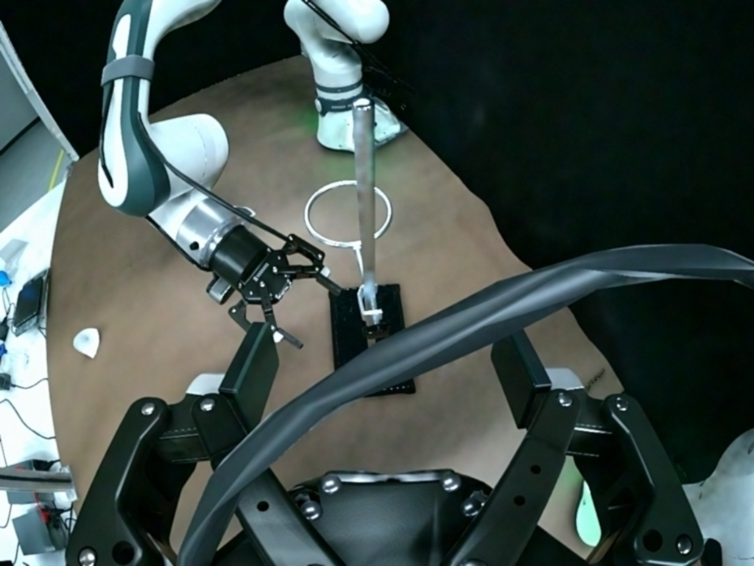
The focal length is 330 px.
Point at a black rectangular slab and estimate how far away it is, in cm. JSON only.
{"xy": [383, 311], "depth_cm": 57.8}
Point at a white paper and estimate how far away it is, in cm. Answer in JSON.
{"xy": [90, 337], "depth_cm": 55.6}
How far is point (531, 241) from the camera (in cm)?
59.5
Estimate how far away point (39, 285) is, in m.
0.587
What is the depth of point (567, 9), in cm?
29.6
